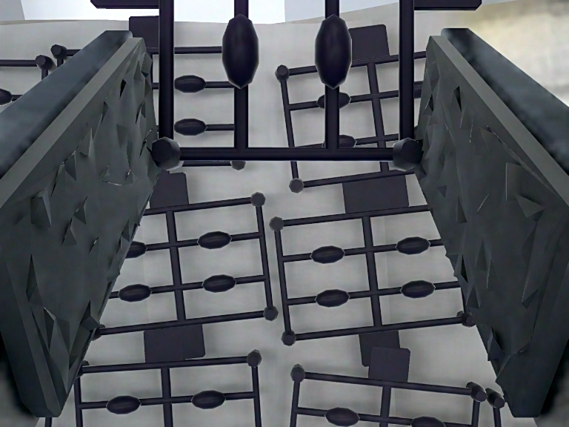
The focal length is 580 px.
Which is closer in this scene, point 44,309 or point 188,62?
point 44,309

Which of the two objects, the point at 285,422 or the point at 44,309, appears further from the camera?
the point at 285,422

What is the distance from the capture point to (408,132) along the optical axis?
9.2cm

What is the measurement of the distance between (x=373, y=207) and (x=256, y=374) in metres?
0.068

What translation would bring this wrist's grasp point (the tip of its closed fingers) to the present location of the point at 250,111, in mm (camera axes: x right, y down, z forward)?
(-12, -19, 112)

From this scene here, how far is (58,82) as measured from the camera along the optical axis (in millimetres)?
66

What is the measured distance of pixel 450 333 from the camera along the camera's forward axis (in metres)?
0.200

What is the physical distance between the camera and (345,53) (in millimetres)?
88

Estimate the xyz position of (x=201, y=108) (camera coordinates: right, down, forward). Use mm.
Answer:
(-29, -37, 204)

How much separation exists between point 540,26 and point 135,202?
0.580ft

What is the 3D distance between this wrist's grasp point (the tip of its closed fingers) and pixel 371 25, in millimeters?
117

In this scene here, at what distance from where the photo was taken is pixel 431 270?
20.1cm

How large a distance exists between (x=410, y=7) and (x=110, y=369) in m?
0.154

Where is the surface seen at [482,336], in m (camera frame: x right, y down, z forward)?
(0.021, 0.013, 0.062)

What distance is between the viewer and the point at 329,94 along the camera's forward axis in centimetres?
9.2

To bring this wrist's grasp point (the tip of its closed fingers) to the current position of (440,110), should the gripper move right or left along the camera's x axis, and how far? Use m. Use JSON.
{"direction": "right", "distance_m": 0.020}

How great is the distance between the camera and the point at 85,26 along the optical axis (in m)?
0.205

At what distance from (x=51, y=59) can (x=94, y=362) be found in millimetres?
105

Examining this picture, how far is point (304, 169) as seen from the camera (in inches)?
7.98

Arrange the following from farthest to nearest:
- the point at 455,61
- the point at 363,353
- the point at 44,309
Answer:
the point at 363,353
the point at 455,61
the point at 44,309

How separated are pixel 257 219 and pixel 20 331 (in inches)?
5.82

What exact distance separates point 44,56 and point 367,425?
16.6 centimetres

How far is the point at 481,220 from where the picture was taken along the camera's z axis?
61mm

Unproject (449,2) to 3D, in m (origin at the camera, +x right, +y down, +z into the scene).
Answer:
(0.026, -0.034, 0.093)

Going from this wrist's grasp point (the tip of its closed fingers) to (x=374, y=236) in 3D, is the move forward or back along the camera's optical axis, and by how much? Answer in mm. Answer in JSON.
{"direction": "forward", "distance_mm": 110}

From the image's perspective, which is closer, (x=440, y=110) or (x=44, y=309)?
(x=44, y=309)

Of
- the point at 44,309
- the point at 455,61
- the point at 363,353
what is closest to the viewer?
the point at 44,309
